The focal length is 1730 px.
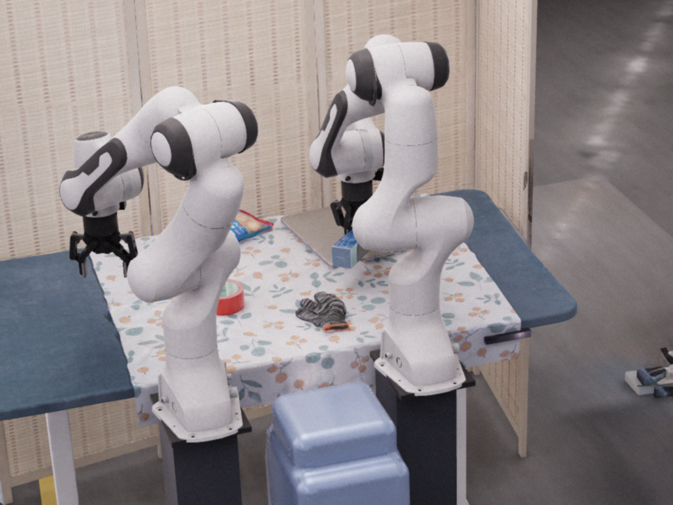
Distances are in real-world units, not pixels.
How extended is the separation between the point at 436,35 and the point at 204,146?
156.5 cm

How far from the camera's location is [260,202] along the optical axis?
4655 millimetres

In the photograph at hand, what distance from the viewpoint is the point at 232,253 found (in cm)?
355.3

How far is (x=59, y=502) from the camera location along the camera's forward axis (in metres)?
4.232

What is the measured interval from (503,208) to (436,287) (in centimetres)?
102.4

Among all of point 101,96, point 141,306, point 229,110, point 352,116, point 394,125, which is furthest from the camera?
point 101,96

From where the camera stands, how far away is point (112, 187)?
11.806 ft

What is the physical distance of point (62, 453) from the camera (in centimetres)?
417.5

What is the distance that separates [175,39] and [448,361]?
1.190 m

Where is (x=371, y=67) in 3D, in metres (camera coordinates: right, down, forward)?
(0.071, -0.380, 3.557)

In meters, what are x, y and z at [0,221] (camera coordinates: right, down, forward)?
(-0.843, -0.078, 4.345)

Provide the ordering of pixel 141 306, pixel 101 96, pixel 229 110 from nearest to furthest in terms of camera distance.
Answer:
1. pixel 229 110
2. pixel 141 306
3. pixel 101 96

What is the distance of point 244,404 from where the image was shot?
3.868 m

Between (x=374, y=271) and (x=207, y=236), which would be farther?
(x=374, y=271)

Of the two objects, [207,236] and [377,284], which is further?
[377,284]

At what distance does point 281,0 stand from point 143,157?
1.110 meters

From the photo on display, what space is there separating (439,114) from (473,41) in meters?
0.220

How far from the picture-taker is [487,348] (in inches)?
156.90

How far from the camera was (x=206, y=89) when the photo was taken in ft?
14.578

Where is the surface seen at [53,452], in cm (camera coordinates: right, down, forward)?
(-68.1, 48.2, 416.7)

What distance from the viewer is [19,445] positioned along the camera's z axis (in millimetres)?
4636

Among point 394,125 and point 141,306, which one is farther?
point 141,306

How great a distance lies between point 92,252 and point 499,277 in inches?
40.32
